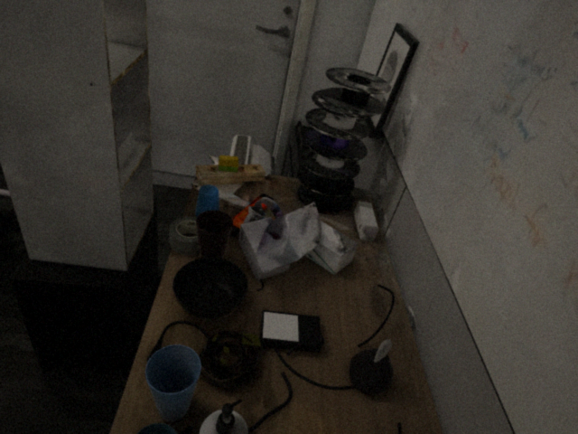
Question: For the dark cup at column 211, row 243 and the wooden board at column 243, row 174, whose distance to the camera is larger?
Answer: the wooden board

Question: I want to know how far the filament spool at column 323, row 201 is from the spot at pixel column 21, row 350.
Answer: 4.2 ft

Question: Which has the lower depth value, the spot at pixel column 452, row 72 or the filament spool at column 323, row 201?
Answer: the spot at pixel column 452, row 72

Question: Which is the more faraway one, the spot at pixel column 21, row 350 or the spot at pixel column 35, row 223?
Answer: the spot at pixel column 21, row 350

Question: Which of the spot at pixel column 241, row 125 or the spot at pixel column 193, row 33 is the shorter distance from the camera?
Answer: the spot at pixel column 193, row 33

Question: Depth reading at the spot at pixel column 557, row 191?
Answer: 1.9 ft

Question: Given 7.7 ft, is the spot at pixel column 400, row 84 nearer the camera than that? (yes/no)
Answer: yes

